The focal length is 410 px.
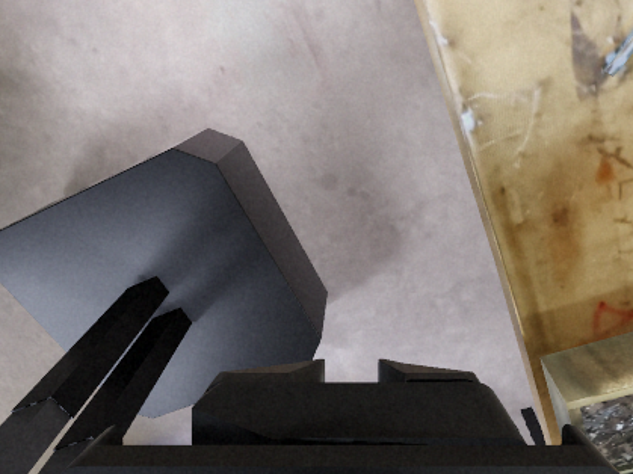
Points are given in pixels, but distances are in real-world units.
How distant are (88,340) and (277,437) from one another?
84.0 centimetres

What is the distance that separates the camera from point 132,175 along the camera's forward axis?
0.88m

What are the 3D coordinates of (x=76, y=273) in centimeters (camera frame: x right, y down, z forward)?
(-53.7, 8.4, 99.7)

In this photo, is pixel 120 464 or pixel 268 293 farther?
pixel 268 293

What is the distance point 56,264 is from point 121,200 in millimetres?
241

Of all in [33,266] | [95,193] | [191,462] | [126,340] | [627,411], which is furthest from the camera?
[33,266]

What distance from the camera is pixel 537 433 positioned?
49.97 inches

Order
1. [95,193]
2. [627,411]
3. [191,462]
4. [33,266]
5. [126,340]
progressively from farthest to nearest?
[33,266] > [95,193] > [126,340] > [627,411] > [191,462]

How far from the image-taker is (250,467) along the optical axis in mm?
74

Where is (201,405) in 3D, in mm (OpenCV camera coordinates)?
(-25, 37, 95)

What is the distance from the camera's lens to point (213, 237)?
0.92 metres

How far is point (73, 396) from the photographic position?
695mm

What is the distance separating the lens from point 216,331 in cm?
103.2

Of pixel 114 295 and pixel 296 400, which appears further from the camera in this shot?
pixel 114 295

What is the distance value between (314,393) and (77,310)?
1.11 m

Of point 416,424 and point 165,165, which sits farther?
point 165,165

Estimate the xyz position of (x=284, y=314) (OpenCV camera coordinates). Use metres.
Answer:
(-0.070, 0.185, 0.991)

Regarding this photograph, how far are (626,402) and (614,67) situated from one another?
0.20 metres

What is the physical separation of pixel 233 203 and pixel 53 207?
1.247ft

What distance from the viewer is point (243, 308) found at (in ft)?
3.27

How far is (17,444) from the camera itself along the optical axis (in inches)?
23.72

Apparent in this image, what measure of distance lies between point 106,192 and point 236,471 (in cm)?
93.3

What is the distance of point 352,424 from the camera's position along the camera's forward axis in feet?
0.28
